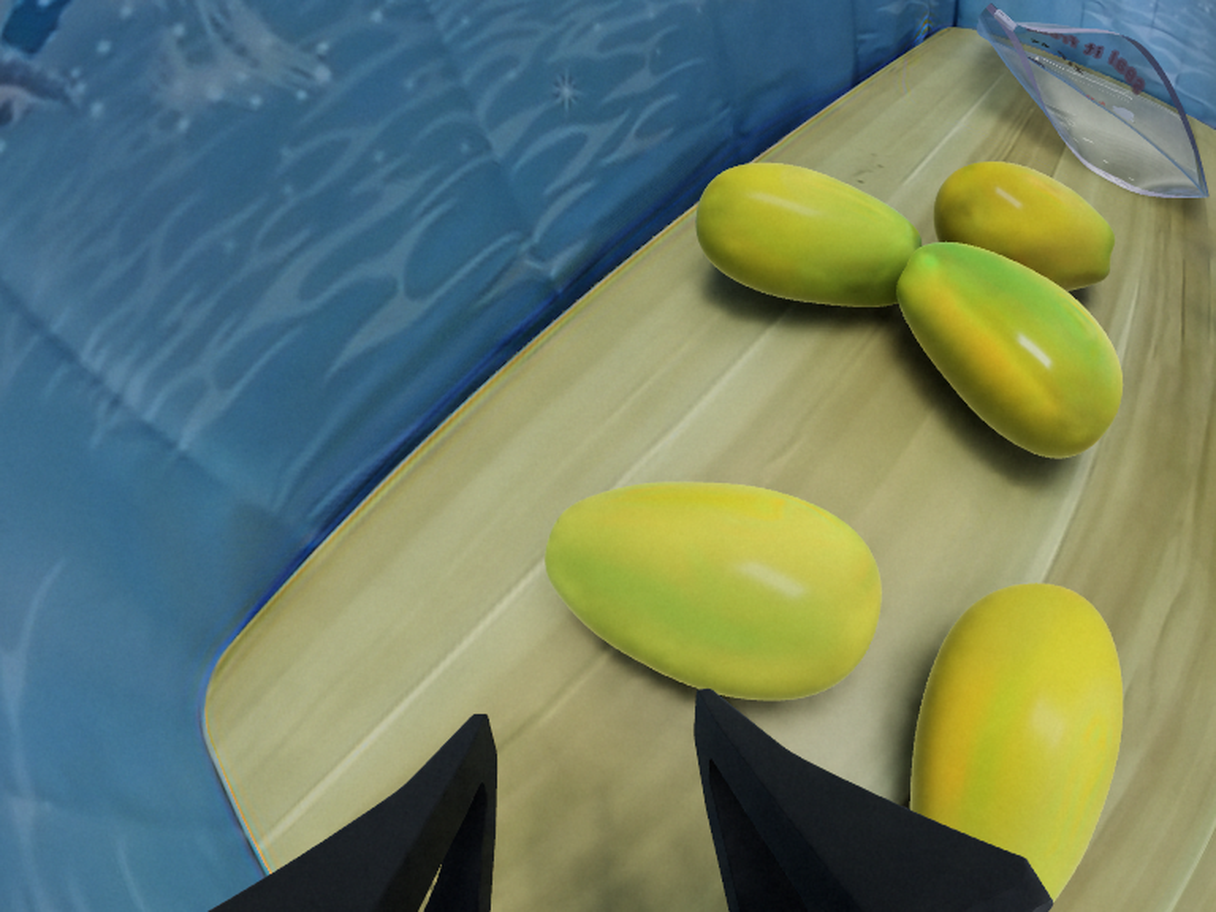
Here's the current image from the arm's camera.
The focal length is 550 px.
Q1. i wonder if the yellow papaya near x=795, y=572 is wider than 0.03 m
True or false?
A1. true

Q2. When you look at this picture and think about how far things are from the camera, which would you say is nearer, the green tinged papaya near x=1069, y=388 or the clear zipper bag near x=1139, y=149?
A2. green tinged papaya

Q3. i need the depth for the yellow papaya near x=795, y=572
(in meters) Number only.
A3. 0.137

